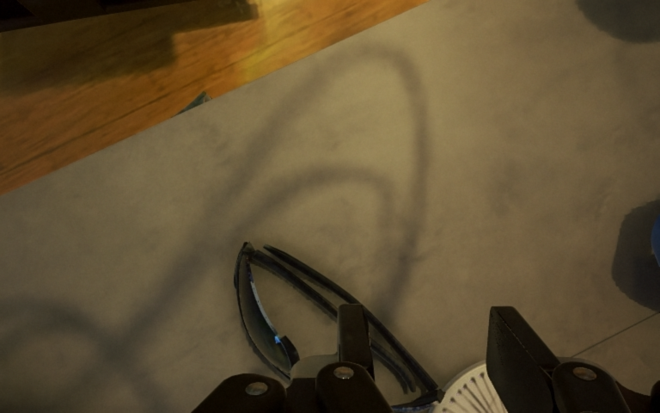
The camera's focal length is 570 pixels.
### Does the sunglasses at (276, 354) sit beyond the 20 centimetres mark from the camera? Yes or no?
yes

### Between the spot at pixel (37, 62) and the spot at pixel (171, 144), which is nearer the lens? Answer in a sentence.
That would be the spot at pixel (171, 144).

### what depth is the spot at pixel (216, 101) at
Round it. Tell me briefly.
32 centimetres from the camera.

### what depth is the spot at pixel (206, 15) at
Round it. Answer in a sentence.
It's roughly 106 centimetres from the lens.

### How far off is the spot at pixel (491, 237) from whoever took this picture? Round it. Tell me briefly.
About 33 centimetres.

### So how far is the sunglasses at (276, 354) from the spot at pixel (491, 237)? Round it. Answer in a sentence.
My estimate is 14 centimetres.

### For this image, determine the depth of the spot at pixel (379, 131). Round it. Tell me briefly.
32 centimetres, roughly.

